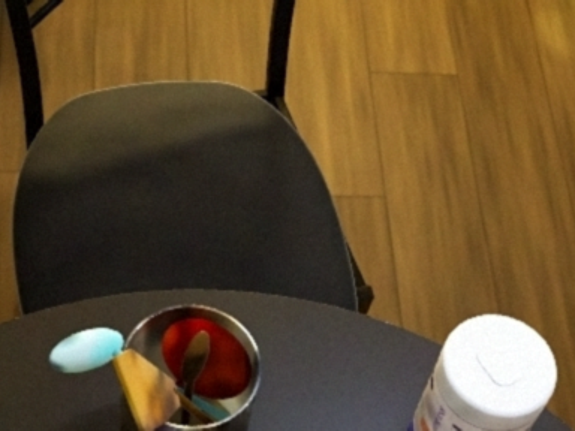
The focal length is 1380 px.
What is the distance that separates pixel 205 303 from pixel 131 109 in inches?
21.63

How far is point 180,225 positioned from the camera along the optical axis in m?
1.90

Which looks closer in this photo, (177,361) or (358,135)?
(177,361)

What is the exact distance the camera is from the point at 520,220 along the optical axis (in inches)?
102.12

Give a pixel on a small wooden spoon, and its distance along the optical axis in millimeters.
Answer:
[187, 373], 1293 millimeters

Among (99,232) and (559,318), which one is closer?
(99,232)

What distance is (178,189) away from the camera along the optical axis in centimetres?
192.4

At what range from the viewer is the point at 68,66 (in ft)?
8.76

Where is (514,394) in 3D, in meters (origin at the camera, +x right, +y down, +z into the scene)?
(0.208, 0.164, 1.260)

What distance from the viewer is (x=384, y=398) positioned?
1.48 metres

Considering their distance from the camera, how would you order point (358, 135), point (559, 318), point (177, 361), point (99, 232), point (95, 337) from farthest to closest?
1. point (358, 135)
2. point (559, 318)
3. point (99, 232)
4. point (177, 361)
5. point (95, 337)

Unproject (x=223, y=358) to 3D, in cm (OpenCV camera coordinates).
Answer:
(-6.1, 13.6, 131.2)

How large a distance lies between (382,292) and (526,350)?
46.38 inches

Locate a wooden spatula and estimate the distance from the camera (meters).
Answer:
(153,392), 1.226 meters

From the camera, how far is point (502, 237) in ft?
8.42

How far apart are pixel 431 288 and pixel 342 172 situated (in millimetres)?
291

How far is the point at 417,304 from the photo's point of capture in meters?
2.46

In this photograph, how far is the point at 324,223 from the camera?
194.0 centimetres

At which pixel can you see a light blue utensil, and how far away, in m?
[104,349], 1.253 m

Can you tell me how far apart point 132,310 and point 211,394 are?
219mm
